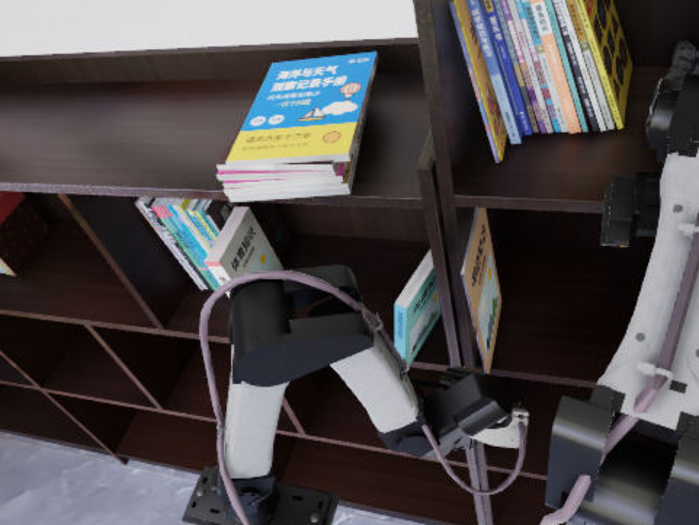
The tall tan book near (490,304) vs the blue yellow book near (291,121), which is nearer the lens? Tell me briefly.
Answer:
The blue yellow book, by the look of it.
Is the spot at pixel (111,447) nearer than 90 centimetres to the camera or not? Answer yes or no.
Answer:
No.
depth from camera for the spot at pixel (188,346)
Tell me briefly.
Answer:
About 166.5 centimetres from the camera.
Next, the distance between the spot at pixel (388,357) and the tall tan book near (490,304). Answer in a sentence.
Answer:
It comes to 41.7 centimetres.
